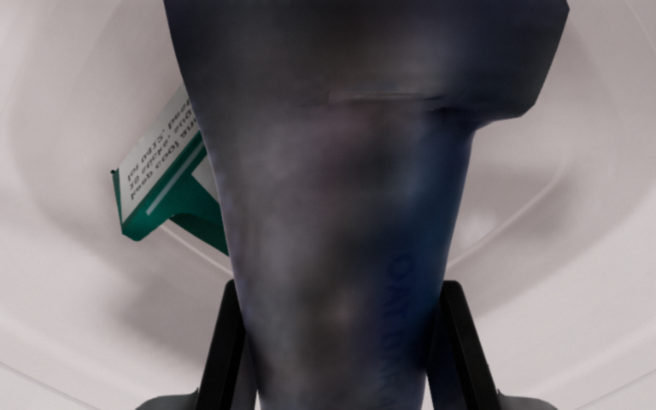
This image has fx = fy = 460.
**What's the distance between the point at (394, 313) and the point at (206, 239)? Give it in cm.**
7.4 cm

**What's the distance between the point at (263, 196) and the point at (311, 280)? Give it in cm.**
1.9 cm

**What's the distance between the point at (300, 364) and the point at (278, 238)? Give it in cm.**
3.3 cm

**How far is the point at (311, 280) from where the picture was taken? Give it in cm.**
7.8 cm

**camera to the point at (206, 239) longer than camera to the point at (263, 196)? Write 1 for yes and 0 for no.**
1

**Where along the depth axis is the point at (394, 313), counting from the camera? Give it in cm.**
8.8 cm

